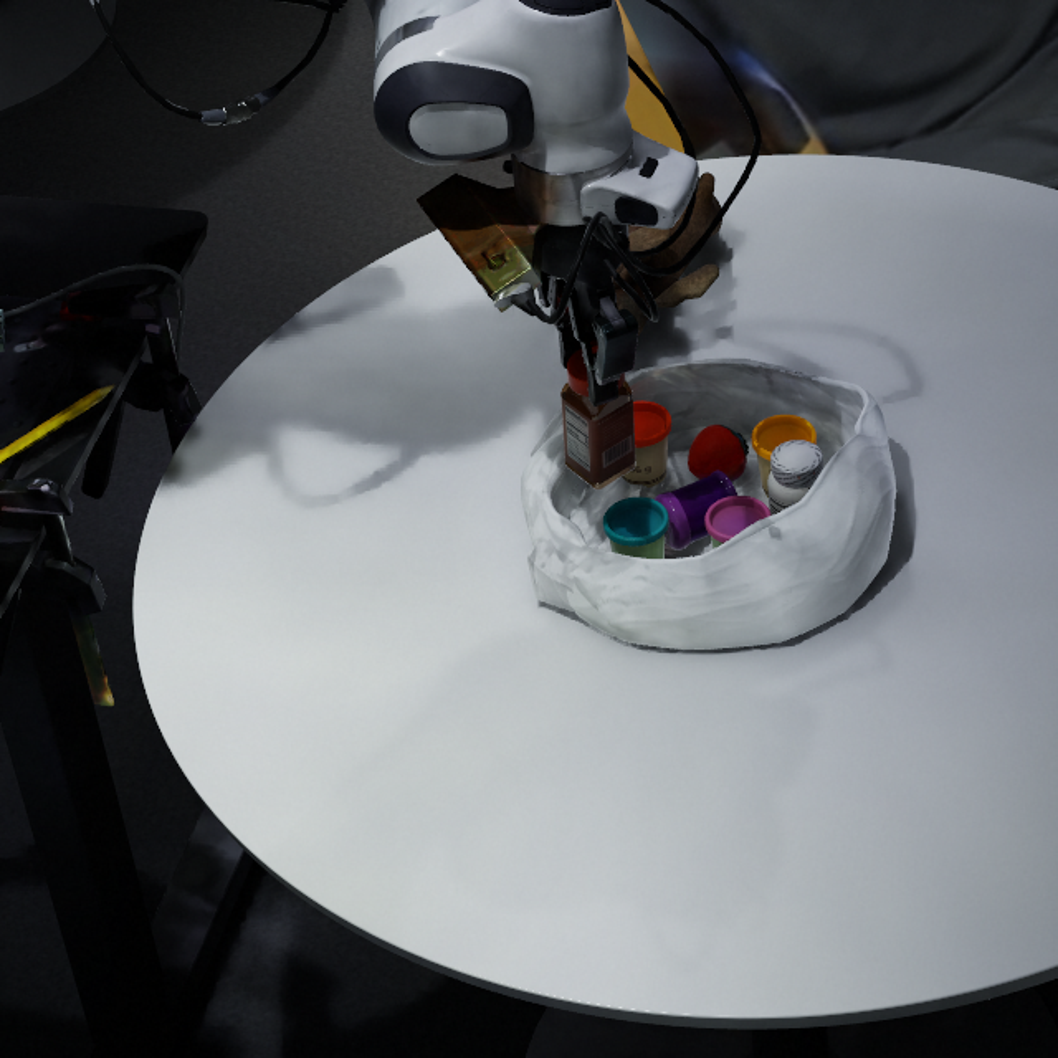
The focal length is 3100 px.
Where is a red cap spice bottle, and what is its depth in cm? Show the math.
Pixel: (599, 452)
Opposite edges: (563, 437), (634, 433)
Span in the image = √((634 - 563)² + (437 - 433)²) = 71 px
Actual span ≈ 5.5 cm
Depth = focal length × actual span / span in the image = 3100 × 5.5 / 71 = 240.1 cm
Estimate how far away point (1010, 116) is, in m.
3.428
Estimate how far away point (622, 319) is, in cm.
226.0
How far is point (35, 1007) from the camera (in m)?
3.094
